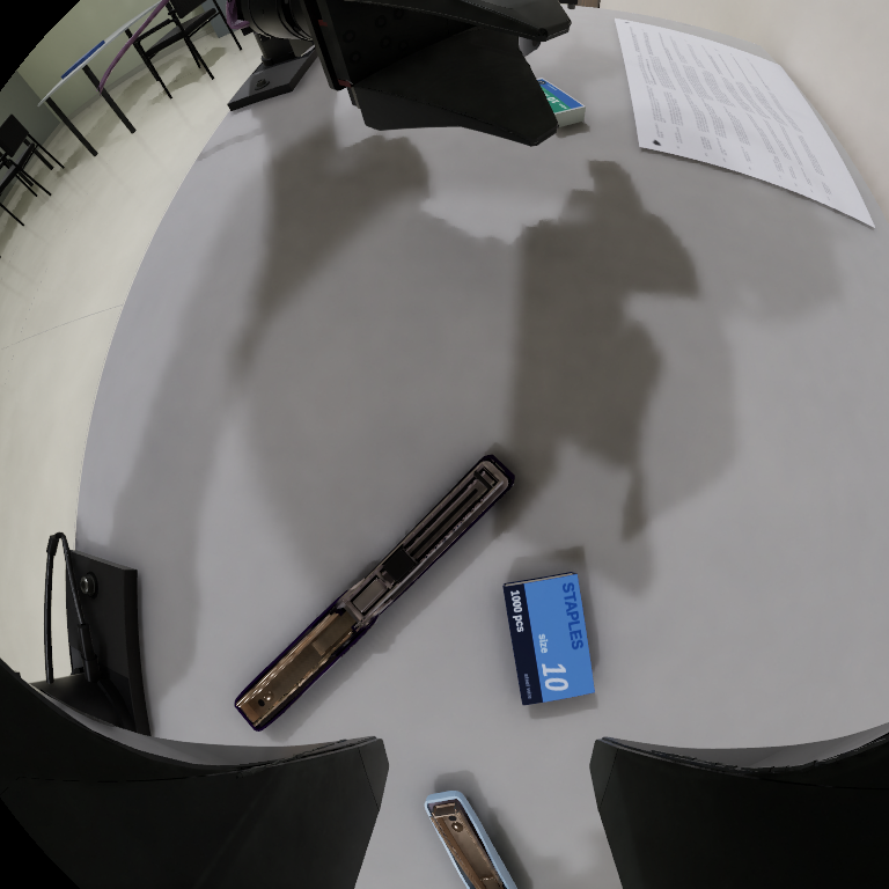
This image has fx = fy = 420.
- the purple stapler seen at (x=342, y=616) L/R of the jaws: left
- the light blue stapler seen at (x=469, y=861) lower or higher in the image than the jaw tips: lower
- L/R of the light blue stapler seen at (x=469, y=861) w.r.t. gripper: left
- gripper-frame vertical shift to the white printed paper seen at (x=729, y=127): 0.293 m up
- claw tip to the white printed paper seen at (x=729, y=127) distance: 0.395 m
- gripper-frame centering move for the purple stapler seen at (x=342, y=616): 0.062 m left, 0.015 m down
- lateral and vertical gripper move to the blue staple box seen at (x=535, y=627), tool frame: 0.017 m right, 0.011 m down
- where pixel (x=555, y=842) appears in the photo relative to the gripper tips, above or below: below
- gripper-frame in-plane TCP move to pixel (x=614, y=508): 0.051 m right, 0.027 m up
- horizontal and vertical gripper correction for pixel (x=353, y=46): 0.046 m left, 0.198 m up
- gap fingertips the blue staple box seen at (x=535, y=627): 0.070 m
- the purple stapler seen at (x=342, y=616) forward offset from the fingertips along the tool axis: 0.076 m
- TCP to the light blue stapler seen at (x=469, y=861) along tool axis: 0.030 m
